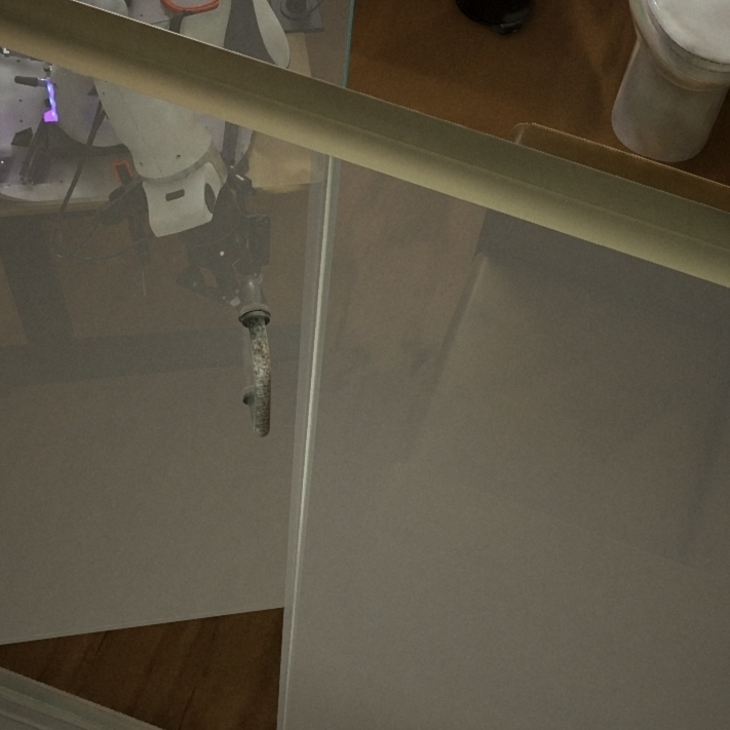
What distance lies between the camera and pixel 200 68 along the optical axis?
568 mm

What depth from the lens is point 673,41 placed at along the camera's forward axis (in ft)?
8.632

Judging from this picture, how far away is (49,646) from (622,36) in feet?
6.498

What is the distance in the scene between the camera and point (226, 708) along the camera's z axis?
7.815 feet

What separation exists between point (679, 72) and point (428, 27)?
2.303 ft

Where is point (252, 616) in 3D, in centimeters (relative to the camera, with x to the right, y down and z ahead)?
(-21.6, 48.1, 246.5)

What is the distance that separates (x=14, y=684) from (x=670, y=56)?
1785 millimetres

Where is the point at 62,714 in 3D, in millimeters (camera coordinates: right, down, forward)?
(-547, 631, 2325)

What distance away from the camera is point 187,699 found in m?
2.385

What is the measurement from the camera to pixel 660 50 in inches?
105.77

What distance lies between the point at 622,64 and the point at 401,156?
2742 millimetres

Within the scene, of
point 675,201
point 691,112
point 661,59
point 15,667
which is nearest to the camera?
point 675,201

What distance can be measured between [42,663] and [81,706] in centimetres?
12.3

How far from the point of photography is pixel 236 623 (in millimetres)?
2457

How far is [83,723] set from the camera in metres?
2.320

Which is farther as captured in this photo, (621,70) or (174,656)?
(621,70)

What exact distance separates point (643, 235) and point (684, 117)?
99.34 inches

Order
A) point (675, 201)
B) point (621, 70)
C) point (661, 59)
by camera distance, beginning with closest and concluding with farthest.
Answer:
point (675, 201)
point (661, 59)
point (621, 70)

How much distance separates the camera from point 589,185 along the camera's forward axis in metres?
0.554

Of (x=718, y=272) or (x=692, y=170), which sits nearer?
(x=718, y=272)

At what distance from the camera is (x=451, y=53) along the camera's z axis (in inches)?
123.50

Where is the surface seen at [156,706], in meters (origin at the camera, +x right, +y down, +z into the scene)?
(-0.385, 0.631, 2.375)

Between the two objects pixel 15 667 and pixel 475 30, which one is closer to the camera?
pixel 15 667
